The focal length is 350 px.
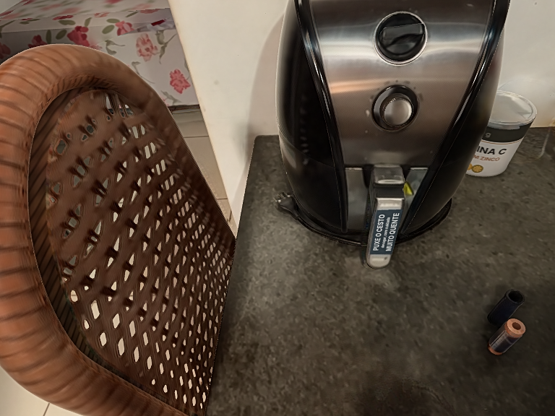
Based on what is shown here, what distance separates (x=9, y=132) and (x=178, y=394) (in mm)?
298

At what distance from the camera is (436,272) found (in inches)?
18.32

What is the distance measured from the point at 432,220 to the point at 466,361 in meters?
0.206

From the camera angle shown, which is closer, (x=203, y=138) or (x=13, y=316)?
(x=13, y=316)

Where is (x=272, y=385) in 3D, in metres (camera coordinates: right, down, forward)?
(-0.006, 0.198, 0.388)

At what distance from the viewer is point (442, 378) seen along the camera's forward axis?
1.243 ft

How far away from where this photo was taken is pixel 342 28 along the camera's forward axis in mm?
337

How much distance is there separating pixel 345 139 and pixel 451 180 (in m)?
0.152

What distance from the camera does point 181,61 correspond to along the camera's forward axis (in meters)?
1.817

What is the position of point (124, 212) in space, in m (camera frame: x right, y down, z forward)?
(-0.143, 0.004, 0.325)

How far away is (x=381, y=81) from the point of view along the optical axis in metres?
0.336

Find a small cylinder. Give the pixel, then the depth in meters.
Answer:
[501, 344], 0.371 meters

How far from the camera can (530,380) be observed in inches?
14.56

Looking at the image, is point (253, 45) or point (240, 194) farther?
point (240, 194)

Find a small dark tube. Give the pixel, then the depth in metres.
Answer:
(512, 302), 0.371 metres

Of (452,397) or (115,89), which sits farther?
(452,397)

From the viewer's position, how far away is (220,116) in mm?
685

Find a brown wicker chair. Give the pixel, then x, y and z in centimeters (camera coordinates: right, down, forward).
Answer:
(100, 385), at (-12.1, 12.1, 23.7)

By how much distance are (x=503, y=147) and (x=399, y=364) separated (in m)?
0.364

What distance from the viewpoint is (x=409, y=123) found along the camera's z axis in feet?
1.144
